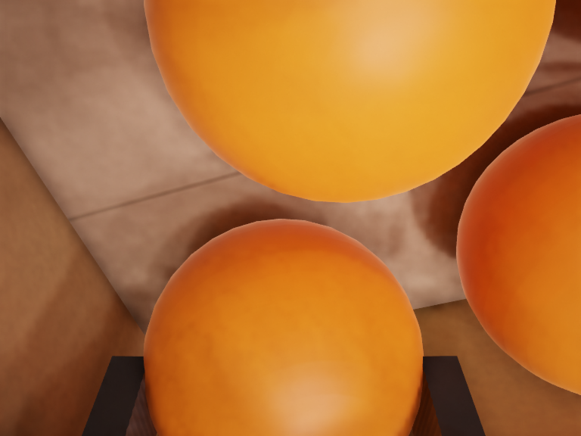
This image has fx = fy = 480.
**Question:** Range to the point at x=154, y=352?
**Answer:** About 92 millimetres.

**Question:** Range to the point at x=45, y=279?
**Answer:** About 123 millimetres.

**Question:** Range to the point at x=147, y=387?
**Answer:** About 94 millimetres.

